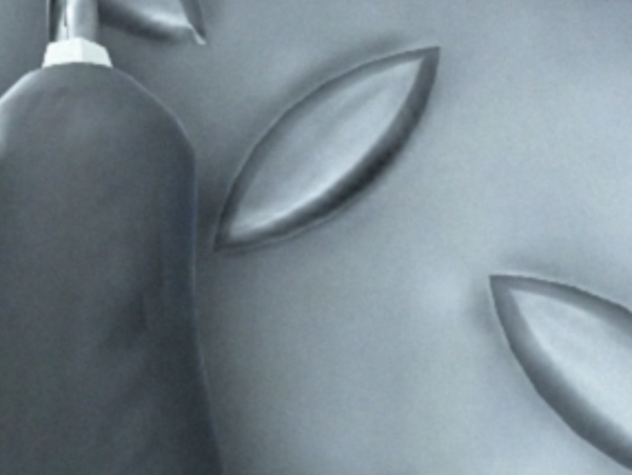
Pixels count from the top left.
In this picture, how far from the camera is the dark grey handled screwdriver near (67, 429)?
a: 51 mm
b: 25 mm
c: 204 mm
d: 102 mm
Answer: d
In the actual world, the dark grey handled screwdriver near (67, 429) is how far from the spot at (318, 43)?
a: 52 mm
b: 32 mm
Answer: a
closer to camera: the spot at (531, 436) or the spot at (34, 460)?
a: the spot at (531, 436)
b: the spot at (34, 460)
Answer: b
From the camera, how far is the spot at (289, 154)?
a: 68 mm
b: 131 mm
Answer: b
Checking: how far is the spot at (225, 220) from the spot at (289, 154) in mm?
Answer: 9 mm
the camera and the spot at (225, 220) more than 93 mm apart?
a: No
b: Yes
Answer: b
